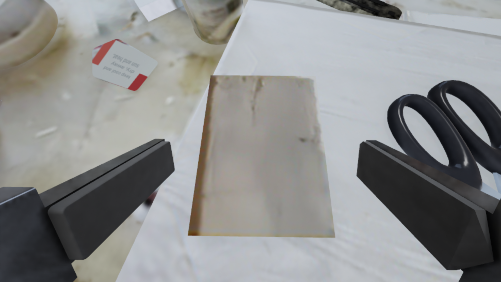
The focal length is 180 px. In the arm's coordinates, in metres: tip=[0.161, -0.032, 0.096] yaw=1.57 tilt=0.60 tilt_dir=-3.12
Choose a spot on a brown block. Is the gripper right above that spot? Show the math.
Brown block: at (245, 186)
Where the gripper would land: (264, 162)
Error right in the image ≈ -0.009 m
Error up in the image ≈ -0.013 m
Image right, in the arm's axes = (cos(yaw), sin(yaw)) = (cos(1.57), sin(1.57)) = (0.001, 1.000)
Image up, in the arm's axes = (-sin(yaw), cos(yaw)) = (-1.000, 0.001)
Move = error right × image right + error up × image up = -0.009 × (0.001, 1.000) + (-0.013) × (-1.000, 0.001) = (0.013, -0.009) m
Target = tip + move = (0.161, -0.032) + (0.013, -0.009) = (0.174, -0.041) m
Length of the move = √(0.013² + (-0.009)²) = 0.016 m
Lined up (within 0.02 m)? 0.016 < 0.02, so yes
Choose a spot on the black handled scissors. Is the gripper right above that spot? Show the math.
Black handled scissors: at (446, 121)
Where the gripper would land: (264, 162)
Error right in the image ≈ 0.123 m
Error up in the image ≈ 0.031 m
Image right, in the arm's axes = (cos(yaw), sin(yaw)) = (cos(1.57), sin(1.57)) = (0.001, 1.000)
Image up, in the arm's axes = (-sin(yaw), cos(yaw)) = (-1.000, 0.001)
Move = error right × image right + error up × image up = 0.123 × (0.001, 1.000) + 0.031 × (-1.000, 0.001) = (-0.031, 0.123) m
Target = tip + move = (0.161, -0.032) + (-0.031, 0.123) = (0.130, 0.091) m
Length of the move = √((-0.031)² + 0.123²) = 0.127 m
Lined up (within 0.02 m)? 0.127 ≥ 0.02, so no
